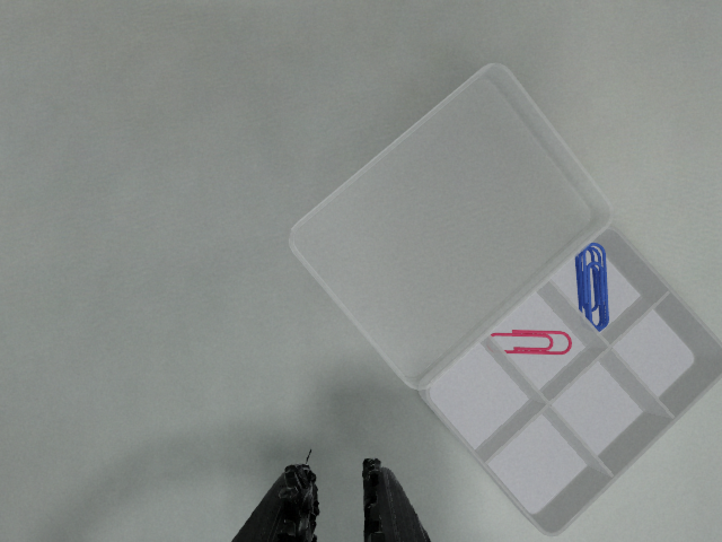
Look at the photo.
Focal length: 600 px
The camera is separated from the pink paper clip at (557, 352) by 19.3 cm.
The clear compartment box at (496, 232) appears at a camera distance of 18.6 cm.
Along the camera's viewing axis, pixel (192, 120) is 20.2 cm out.
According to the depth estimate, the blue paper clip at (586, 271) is 19.2 cm from the camera.
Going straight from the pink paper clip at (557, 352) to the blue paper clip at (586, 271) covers 2.8 cm.
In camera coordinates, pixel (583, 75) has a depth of 21.0 cm.
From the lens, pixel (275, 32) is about 20.7 cm away.
